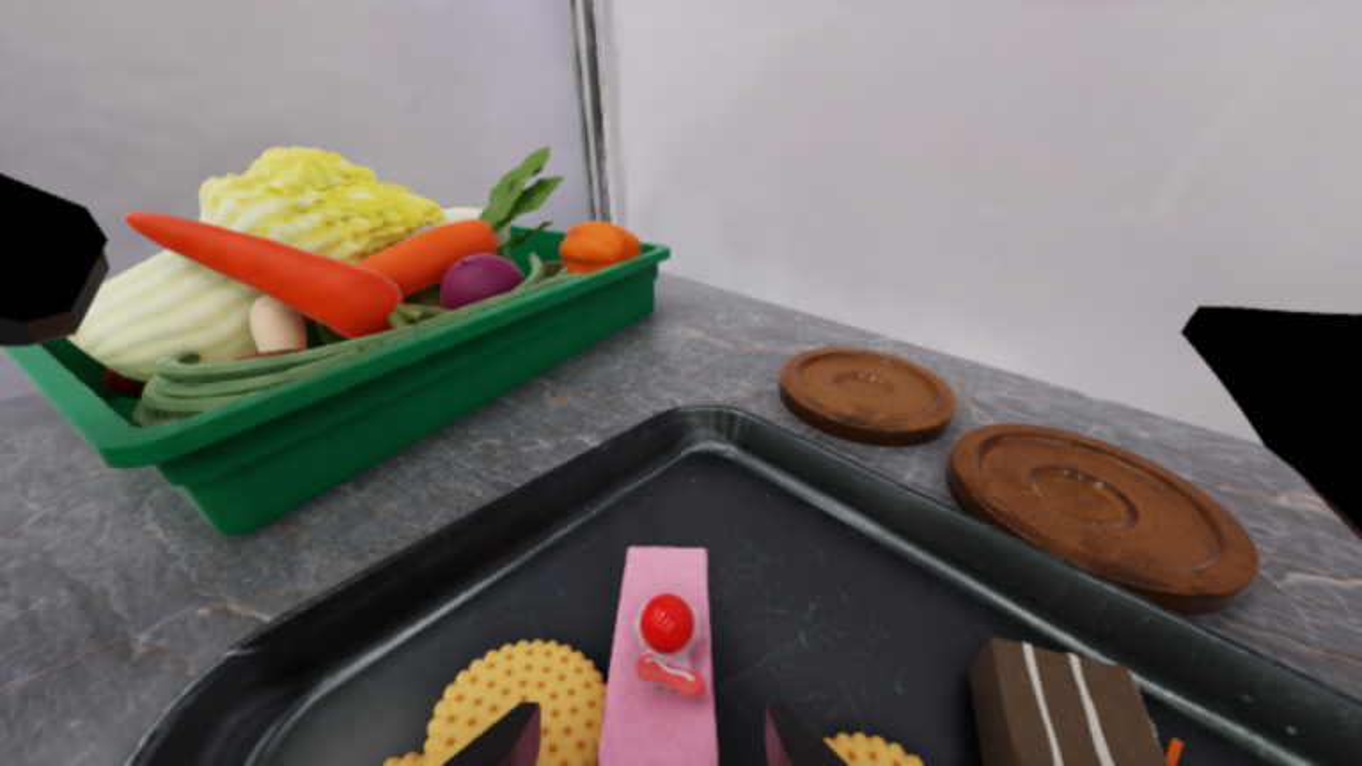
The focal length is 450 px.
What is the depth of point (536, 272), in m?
0.341
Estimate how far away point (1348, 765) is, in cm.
12.0
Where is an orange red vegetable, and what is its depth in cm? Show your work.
Location: (281, 273)
Endpoints: (270, 297), (295, 246)
Size in pixels = sqrt((295 - 270)**2 + (297 - 246)**2) = 57 px
True size ~ 3.2 cm
Distance from the camera = focal length * true size / size in pixels = 450 * 3.2 / 57 = 25.3 cm
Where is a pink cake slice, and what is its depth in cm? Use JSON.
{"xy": [671, 701], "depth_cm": 11.1}
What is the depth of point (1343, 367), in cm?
1.1
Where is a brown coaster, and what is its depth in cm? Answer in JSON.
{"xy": [915, 394], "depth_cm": 29.3}
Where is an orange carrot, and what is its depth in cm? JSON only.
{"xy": [431, 249], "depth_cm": 32.7}
